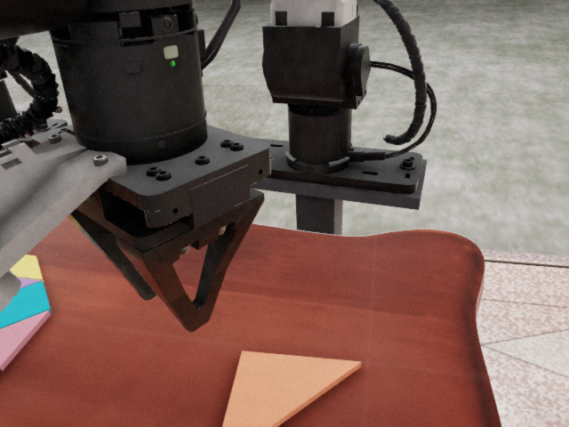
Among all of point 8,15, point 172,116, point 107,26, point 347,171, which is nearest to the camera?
point 8,15

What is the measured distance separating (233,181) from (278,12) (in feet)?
0.781

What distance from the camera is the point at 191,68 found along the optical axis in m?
0.182

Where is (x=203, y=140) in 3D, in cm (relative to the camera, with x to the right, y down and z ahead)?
(-3.6, -3.2, 20.0)

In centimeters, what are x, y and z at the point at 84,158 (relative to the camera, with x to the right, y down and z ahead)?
(-7.9, -2.2, 17.7)

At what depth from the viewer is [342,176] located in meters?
0.447

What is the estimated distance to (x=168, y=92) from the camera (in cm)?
17.5

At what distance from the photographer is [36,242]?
16.4 centimetres

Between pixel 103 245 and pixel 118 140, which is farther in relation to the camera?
pixel 103 245

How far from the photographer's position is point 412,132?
0.432m

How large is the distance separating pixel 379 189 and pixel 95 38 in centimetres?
32.4

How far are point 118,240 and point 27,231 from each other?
1.37 inches

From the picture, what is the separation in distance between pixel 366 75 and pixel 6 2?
0.333 m

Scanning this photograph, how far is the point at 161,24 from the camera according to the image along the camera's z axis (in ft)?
0.535

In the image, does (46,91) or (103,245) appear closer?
(46,91)

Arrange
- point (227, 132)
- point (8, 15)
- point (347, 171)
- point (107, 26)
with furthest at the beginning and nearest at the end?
point (347, 171) → point (227, 132) → point (107, 26) → point (8, 15)

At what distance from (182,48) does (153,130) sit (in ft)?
0.109

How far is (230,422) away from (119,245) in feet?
0.424

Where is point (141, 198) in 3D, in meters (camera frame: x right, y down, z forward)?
(-0.050, -0.005, 0.159)

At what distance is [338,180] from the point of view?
44.8 centimetres

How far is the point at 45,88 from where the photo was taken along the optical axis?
18.3 centimetres

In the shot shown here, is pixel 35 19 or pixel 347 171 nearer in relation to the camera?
pixel 35 19

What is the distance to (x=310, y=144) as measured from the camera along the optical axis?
44.0cm
